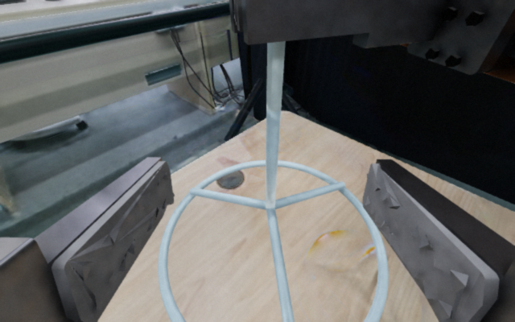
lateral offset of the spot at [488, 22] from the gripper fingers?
63 mm right to line up with the spot at [488, 22].
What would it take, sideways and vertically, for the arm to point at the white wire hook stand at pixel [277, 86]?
That's 3 mm right and 26 mm up.
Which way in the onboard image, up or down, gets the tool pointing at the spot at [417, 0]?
Up, in the image.
